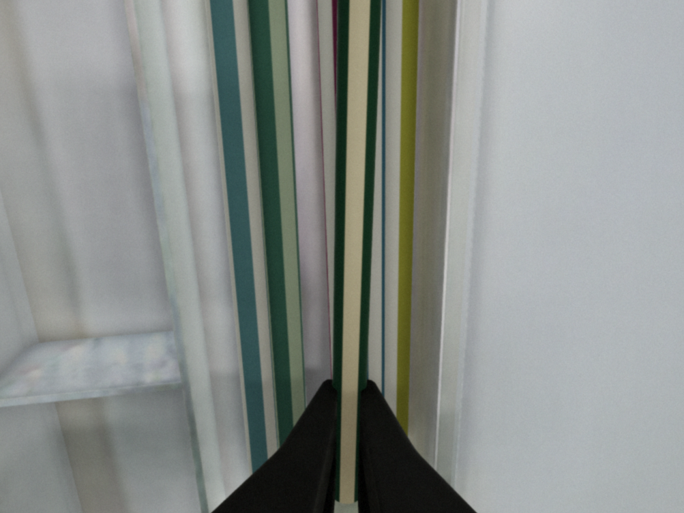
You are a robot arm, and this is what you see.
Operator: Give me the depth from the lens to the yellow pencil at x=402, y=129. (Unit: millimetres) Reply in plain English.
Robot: Seen from the camera, the yellow pencil at x=402, y=129 lies at a depth of 95 mm.
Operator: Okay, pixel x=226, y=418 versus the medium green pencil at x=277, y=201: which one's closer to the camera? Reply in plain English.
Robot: Looking at pixel x=226, y=418 and the medium green pencil at x=277, y=201, the camera sits closer to the medium green pencil at x=277, y=201.
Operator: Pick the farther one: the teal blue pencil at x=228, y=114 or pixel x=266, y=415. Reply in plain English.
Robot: Of the teal blue pencil at x=228, y=114 and pixel x=266, y=415, the one with the larger depth is pixel x=266, y=415.
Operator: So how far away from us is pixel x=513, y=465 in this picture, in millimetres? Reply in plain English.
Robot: In this image, the depth of pixel x=513, y=465 is roughly 116 mm.
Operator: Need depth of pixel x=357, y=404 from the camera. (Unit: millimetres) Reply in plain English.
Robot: The photo places pixel x=357, y=404 at a depth of 103 mm.
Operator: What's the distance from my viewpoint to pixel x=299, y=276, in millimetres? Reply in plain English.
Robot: The camera is separated from pixel x=299, y=276 by 104 mm.
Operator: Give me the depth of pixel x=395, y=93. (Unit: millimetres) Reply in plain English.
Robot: In this image, the depth of pixel x=395, y=93 is roughly 93 mm.
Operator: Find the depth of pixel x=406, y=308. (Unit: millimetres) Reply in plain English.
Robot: The range from the camera to pixel x=406, y=308 is 108 mm.
